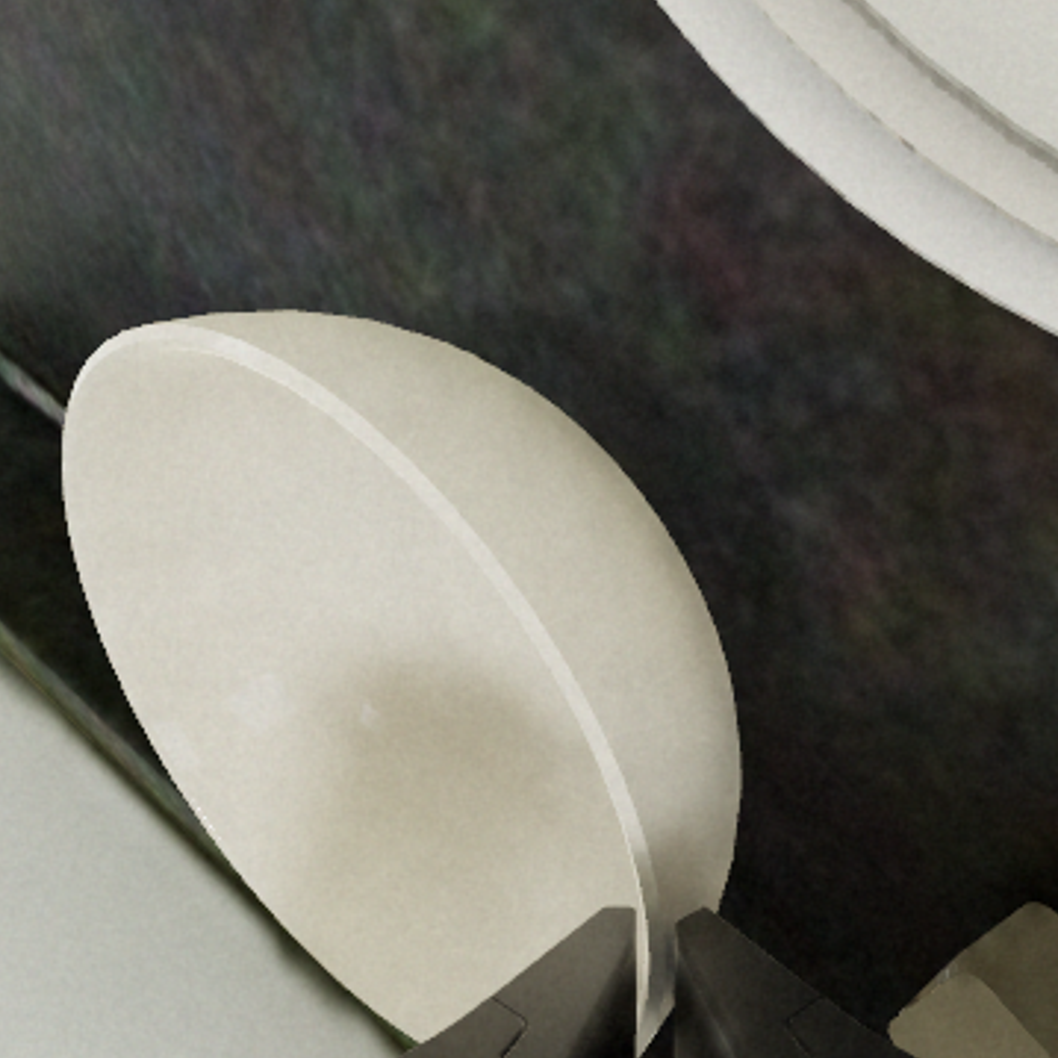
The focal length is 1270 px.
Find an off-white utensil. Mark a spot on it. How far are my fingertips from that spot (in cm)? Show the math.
Where the fingertips would meet: pixel (662, 932), depth ≈ 15.2 cm
Off-white utensil: pixel (440, 640), depth ≈ 21.6 cm
Ahead = object depth - fingertip depth = 21.6 - 15.2 = 6.4 cm
Right of the fingertips ≈ -3.7 cm
Down from the fingertips ≈ -3.4 cm
Distance = √(ahead² + right² + down²) = √(6.4² + (-3.7)² + (-3.4)²) = 8.1 cm
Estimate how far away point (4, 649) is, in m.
0.34
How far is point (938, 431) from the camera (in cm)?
18.0
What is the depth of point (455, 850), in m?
0.22
